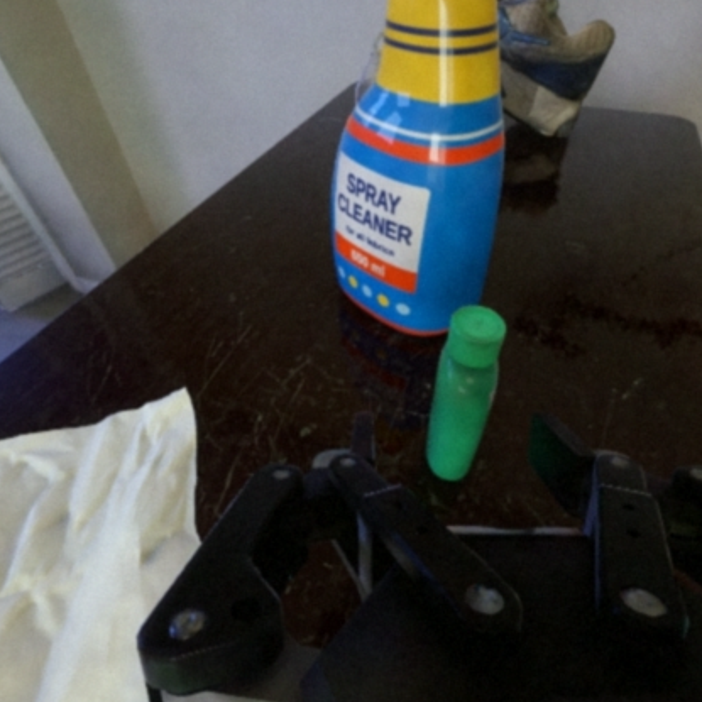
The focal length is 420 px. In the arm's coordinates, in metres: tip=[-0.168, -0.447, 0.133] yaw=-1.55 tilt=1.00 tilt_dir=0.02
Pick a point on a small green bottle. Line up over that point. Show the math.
Small green bottle: at (466, 388)
Spot straight below the gripper: (430, 496)
Offset right in the picture ≈ 0.008 m
Offset up in the picture ≈ 0.014 m
Picture right, in the arm's axes = (cos(yaw), sin(yaw)) = (cos(-1.55), sin(-1.55)) = (0.021, -1.000)
Picture up, in the arm's axes = (-sin(yaw), cos(yaw)) = (1.000, 0.021)
Move = offset right × picture right + offset up × picture up = 0.008 × (0.021, -1.000) + 0.014 × (1.000, 0.021) = (0.014, -0.008) m
Target = tip + move = (-0.168, -0.447) + (0.014, -0.008) = (-0.154, -0.455) m
Distance to move = √(0.014² + (-0.008)²) = 0.016 m
Lined up before moving (within 0.02 m)? 0.016 < 0.02, so yes
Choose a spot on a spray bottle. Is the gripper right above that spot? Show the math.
Spray bottle: at (442, 139)
Spot straight below the gripper: (430, 496)
Offset right in the picture ≈ 0.003 m
Offset up in the picture ≈ 0.123 m
Picture right, in the arm's axes = (cos(yaw), sin(yaw)) = (cos(-1.55), sin(-1.55)) = (0.021, -1.000)
Picture up, in the arm's axes = (-sin(yaw), cos(yaw)) = (1.000, 0.021)
Move = offset right × picture right + offset up × picture up = 0.003 × (0.021, -1.000) + 0.123 × (1.000, 0.021) = (0.123, 0.000) m
Target = tip + move = (-0.168, -0.447) + (0.123, 0.000) = (-0.045, -0.447) m
Distance to move = √(0.123² + 0.000²) = 0.123 m
Lined up (within 0.02 m)? 0.123 ≥ 0.02, so no
